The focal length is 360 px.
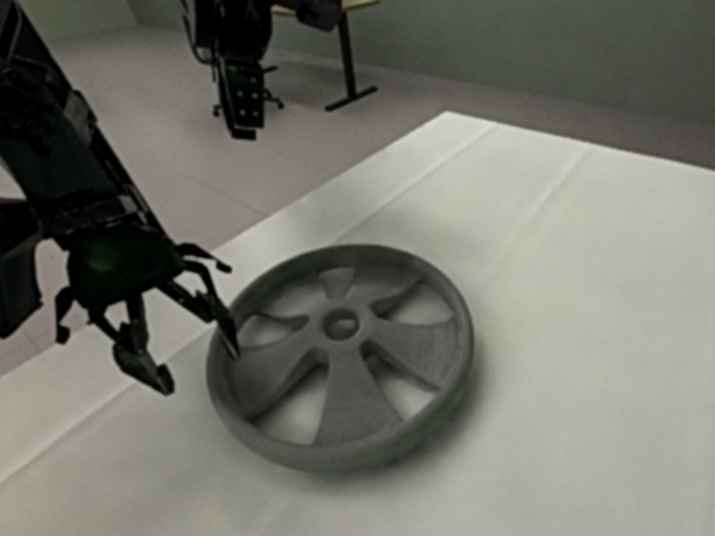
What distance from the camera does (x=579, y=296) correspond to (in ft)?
1.413

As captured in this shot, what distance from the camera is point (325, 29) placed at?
0.502 metres

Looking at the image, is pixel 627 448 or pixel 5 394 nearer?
pixel 627 448

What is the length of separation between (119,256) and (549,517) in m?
0.394

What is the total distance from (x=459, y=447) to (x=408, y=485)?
60mm

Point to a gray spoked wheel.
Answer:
[415, 349]

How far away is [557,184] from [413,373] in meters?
0.495

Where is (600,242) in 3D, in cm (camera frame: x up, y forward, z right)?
(3.7, 50.2, 38.3)

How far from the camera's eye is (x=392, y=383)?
1.256 feet

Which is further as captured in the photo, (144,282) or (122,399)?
(122,399)

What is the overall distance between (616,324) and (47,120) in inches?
21.39

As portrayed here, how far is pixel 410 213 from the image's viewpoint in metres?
0.624

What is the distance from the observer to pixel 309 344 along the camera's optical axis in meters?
0.386

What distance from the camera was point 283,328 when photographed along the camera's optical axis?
0.467m

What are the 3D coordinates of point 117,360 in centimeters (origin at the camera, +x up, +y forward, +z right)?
(-7.6, 30.7, -18.1)

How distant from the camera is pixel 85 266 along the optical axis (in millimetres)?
278

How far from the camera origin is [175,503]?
33.1 cm
